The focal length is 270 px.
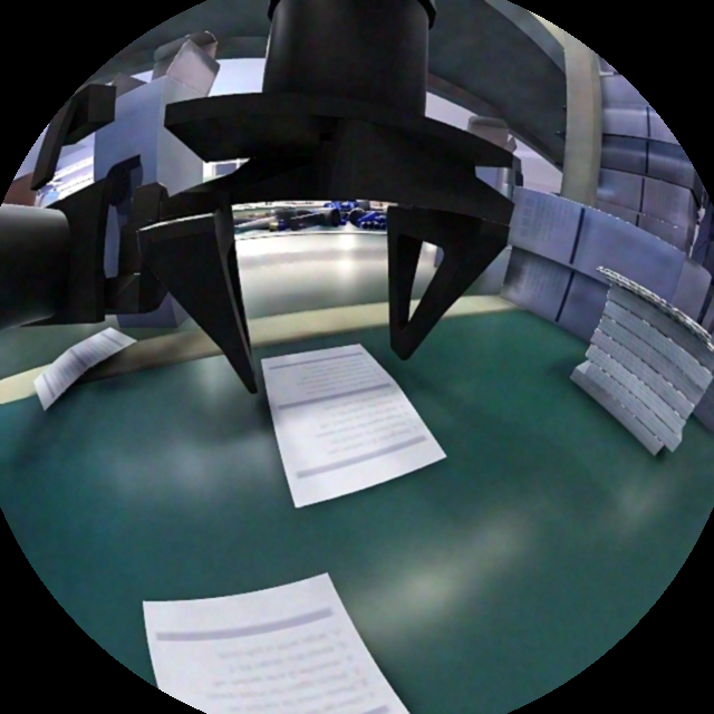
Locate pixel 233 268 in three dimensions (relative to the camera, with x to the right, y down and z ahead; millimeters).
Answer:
(-50, -36, 96)

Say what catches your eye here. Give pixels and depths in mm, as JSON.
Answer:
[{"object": "white leaflet", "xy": [341, 446], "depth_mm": 92}]

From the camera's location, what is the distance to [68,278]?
0.220ft

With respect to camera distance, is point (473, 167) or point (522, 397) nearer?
point (473, 167)

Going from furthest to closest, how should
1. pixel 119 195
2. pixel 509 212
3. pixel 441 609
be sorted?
pixel 119 195, pixel 509 212, pixel 441 609

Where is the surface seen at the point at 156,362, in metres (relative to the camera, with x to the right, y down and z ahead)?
(-0.118, 0.003, 0.127)

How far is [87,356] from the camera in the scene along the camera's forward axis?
11.5cm

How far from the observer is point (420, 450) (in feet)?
0.306

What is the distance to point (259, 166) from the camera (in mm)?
84

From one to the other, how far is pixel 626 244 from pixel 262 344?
11.89 inches

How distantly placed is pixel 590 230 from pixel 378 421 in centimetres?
24.8

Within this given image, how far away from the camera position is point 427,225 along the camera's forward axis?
99 mm

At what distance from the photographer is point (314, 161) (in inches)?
2.41

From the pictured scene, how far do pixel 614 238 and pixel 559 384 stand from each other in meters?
0.153

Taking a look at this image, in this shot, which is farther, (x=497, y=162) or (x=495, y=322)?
(x=495, y=322)

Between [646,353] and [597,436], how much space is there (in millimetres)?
58

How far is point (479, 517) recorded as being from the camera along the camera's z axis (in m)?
0.071

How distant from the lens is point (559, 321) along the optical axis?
218mm
